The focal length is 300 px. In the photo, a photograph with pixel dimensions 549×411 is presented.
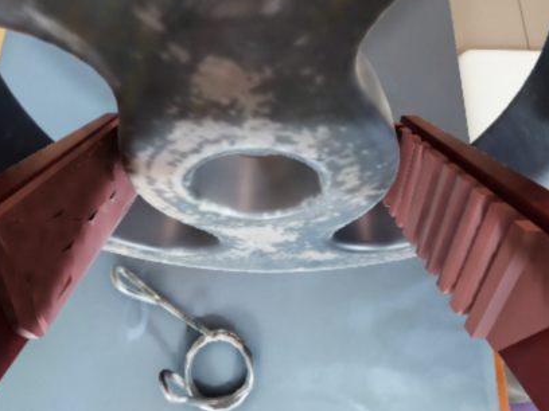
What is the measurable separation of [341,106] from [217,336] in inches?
7.28

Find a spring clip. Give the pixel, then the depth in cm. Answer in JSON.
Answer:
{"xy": [248, 386], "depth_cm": 19.7}

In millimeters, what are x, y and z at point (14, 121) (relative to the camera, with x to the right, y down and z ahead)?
(-65, -21, 67)

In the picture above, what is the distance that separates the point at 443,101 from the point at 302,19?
0.24 m

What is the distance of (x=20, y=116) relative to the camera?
6.9 centimetres

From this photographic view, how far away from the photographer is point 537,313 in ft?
0.14

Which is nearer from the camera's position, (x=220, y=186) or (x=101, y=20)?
(x=101, y=20)

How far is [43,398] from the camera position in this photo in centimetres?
19.8

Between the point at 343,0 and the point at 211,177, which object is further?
the point at 211,177

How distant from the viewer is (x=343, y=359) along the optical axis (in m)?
0.21

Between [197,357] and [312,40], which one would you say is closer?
[312,40]

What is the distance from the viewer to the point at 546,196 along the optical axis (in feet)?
0.14

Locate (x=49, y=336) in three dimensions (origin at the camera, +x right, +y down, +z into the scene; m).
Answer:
(-0.149, 0.084, 0.201)

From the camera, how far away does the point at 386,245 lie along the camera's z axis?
11.0 centimetres

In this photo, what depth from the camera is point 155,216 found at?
0.12 metres

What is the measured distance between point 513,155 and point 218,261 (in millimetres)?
97

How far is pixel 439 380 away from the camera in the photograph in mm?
216

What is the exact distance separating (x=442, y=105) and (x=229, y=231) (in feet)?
0.71
